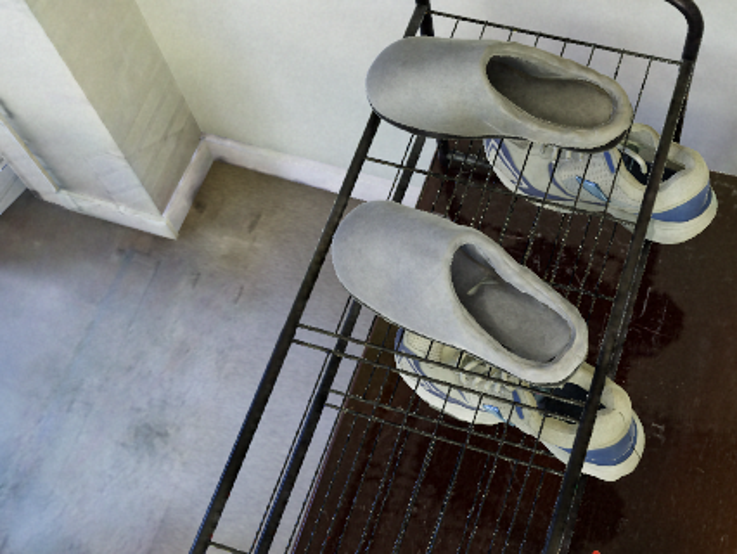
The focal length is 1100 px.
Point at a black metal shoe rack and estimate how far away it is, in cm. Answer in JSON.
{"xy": [557, 532], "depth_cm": 91.5}
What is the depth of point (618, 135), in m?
1.047
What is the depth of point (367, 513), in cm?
126.3
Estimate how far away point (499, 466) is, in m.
1.273
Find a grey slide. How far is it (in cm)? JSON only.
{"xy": [471, 293], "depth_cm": 98.4}
